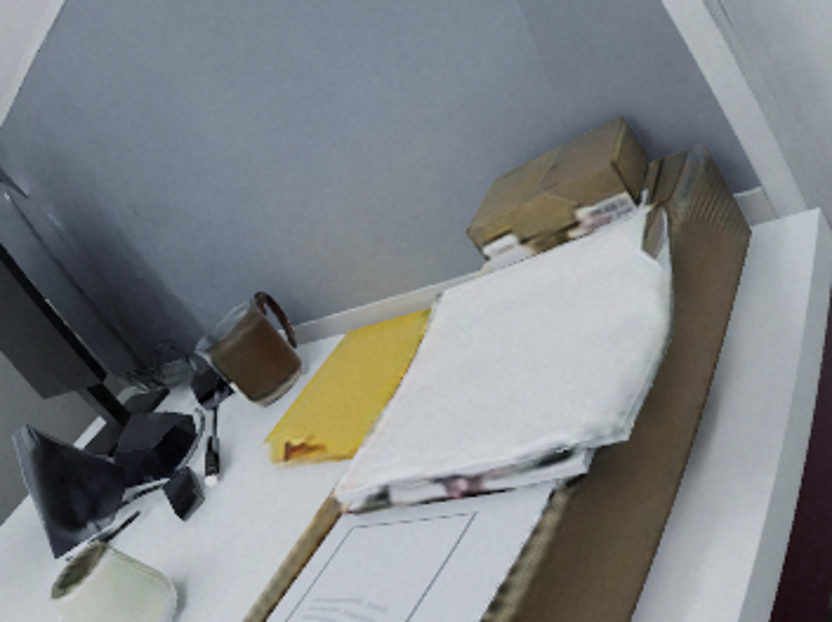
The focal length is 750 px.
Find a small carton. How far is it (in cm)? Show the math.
Position in the image: (550, 184)
Endpoints: (471, 241), (645, 155)
Size in pixels = √((645 - 471)² + (241 - 155)²) = 194 px
Physical size ≈ 14.4 cm
Depth = focal length × physical size / size in pixels = 750 × 14.4 / 194 = 55.7 cm
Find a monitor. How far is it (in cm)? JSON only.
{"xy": [27, 349], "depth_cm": 122.1}
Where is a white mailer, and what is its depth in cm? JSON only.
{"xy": [538, 349], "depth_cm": 39.8}
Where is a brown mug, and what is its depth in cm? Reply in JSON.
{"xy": [239, 340], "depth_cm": 86.1}
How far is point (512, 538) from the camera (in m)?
0.30
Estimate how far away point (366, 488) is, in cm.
38.4
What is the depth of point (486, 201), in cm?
57.4
